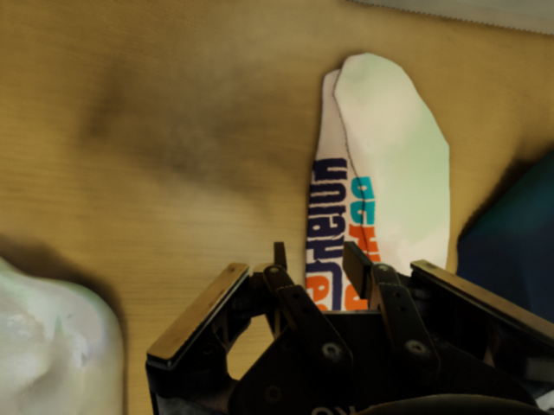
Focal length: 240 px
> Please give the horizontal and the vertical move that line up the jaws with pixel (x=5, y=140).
21.4 centimetres to the left and 7.9 centimetres up should do it.
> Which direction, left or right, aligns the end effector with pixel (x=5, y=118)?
Easy: left.
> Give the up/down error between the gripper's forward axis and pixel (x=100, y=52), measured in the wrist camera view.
Go 13.9 centimetres up.
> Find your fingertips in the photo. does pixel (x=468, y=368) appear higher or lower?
Pixel (x=468, y=368) is lower in the photo.
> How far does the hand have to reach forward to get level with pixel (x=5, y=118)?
It's 2.0 centimetres.
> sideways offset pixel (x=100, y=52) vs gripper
14.8 centimetres to the left, roughly.
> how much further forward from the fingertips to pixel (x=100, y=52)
About 3.4 centimetres, forward only.
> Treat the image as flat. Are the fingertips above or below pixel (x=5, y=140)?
In the image, the fingertips are below pixel (x=5, y=140).
